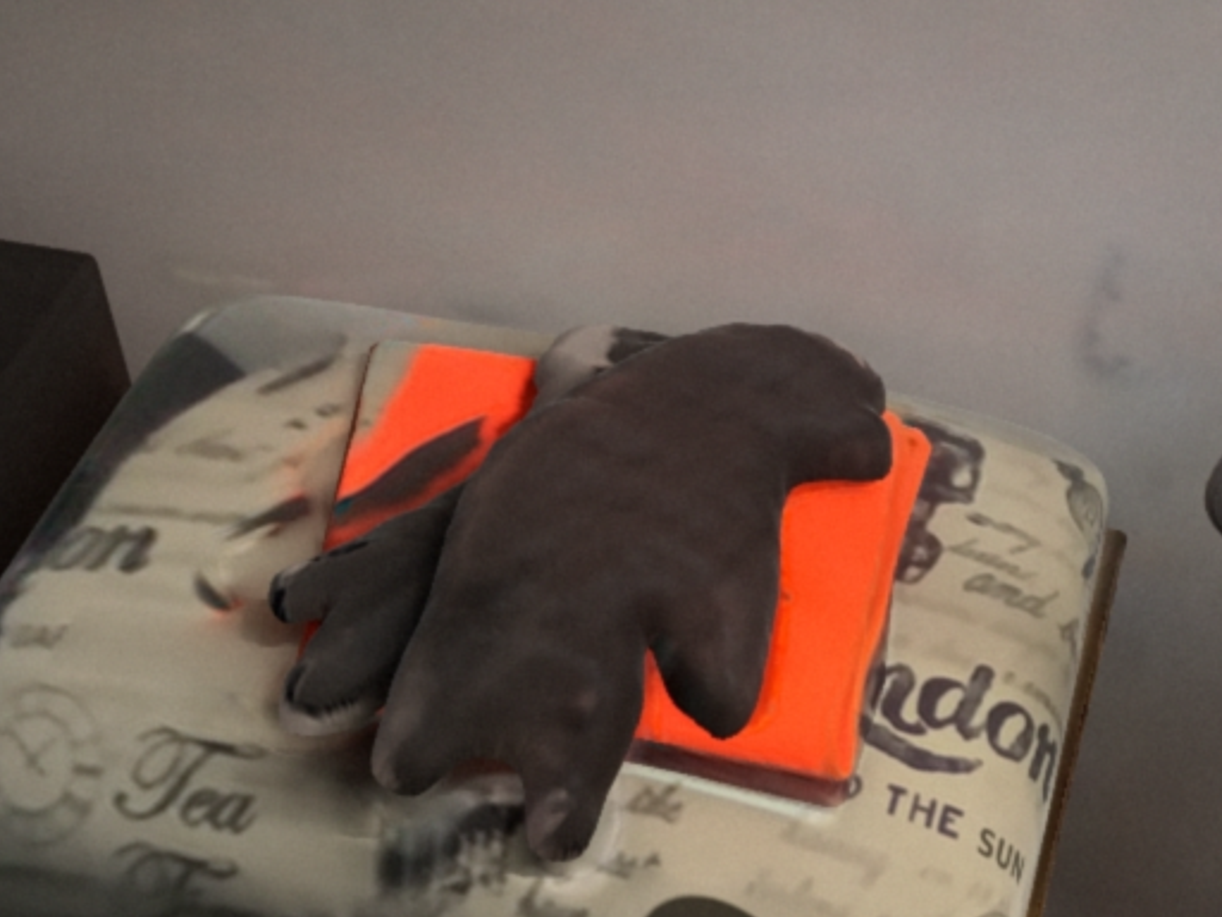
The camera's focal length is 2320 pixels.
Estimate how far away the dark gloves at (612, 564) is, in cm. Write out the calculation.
Physical size ≈ 12.1 cm
Opposite edges: (467, 482), (768, 653)
Apparent size = √((768 - 467)² + (653 - 482)²) = 346 px
Depth = focal length · physical size / apparent size = 2320 · 12.1 / 346 = 81.1 cm
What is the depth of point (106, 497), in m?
0.905
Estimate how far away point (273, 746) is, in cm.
80.3
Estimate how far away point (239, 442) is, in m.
0.915
